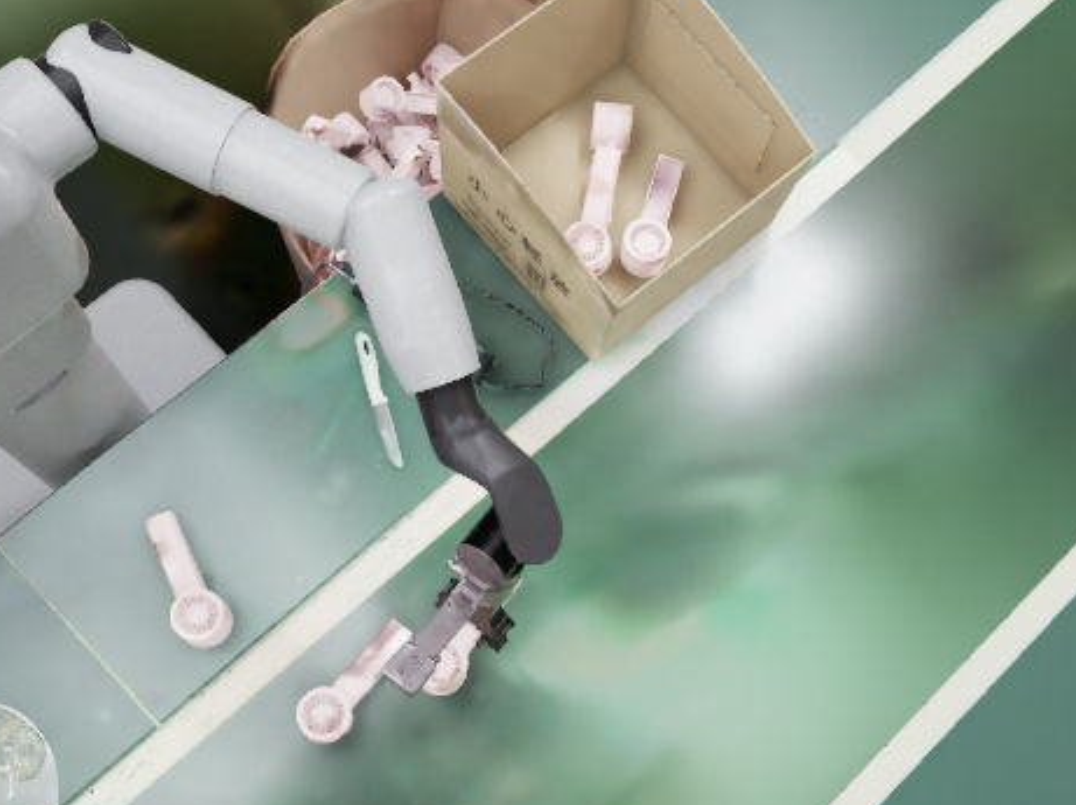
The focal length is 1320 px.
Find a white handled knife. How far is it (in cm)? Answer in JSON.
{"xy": [376, 390], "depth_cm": 164.3}
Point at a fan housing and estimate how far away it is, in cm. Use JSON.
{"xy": [650, 239], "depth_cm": 169.5}
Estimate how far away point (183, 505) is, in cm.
158.5
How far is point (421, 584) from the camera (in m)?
1.60
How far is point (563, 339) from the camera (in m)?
1.70
